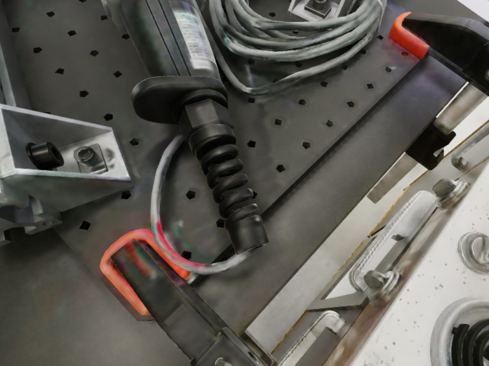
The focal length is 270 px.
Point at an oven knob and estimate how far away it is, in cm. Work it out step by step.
Pixel: (376, 279)
Edge pixels: (367, 271), (386, 290)
Size in pixels = √((386 − 367)² + (290 − 271)²) = 27 px
True size ≈ 3.5 cm
Depth = focal length × true size ÷ size in pixels = 270 × 3.5 ÷ 27 = 35.0 cm
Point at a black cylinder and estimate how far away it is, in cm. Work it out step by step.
Pixel: (187, 49)
Edge pixels: (137, 115), (225, 88)
Size in pixels = √((225 − 137)² + (115 − 88)²) = 92 px
True size ≈ 4.6 cm
Depth = focal length × true size ÷ size in pixels = 270 × 4.6 ÷ 92 = 13.5 cm
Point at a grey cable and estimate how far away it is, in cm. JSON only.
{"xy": [355, 30], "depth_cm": 19.5}
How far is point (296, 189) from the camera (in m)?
0.18
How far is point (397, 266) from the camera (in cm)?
41.0
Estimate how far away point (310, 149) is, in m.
0.18
